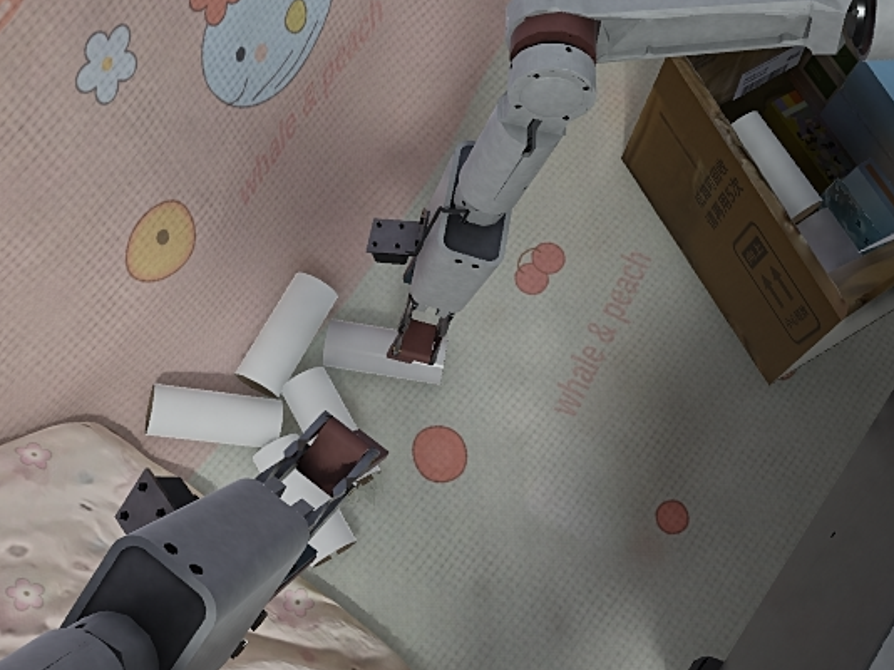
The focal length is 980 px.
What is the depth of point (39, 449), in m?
0.699
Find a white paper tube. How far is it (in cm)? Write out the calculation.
Position in the image: (290, 342)
Edge pixels: (254, 388), (319, 280)
Apparent size = √((319 − 254)² + (388 − 280)²) = 126 px
Real size ≈ 10.8 cm
Distance from the camera = focal length × real size ÷ apparent size = 980 × 10.8 ÷ 126 = 84.0 cm
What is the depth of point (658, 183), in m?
0.889
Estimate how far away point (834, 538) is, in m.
0.569
